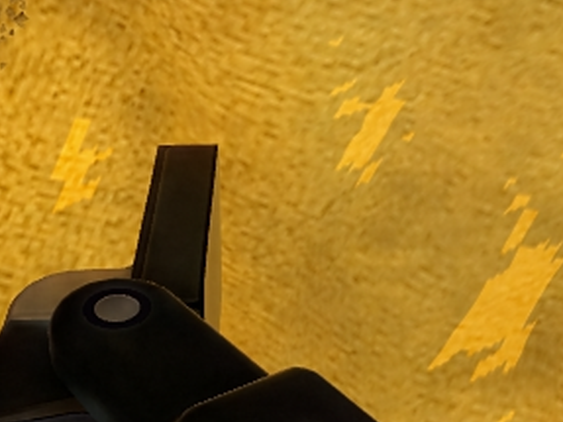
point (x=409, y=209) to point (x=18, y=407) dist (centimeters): 12
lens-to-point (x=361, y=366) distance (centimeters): 23
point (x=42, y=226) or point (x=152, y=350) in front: point (x=152, y=350)
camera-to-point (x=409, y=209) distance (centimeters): 22
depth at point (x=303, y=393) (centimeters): 10
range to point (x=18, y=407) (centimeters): 11
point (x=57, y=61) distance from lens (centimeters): 21
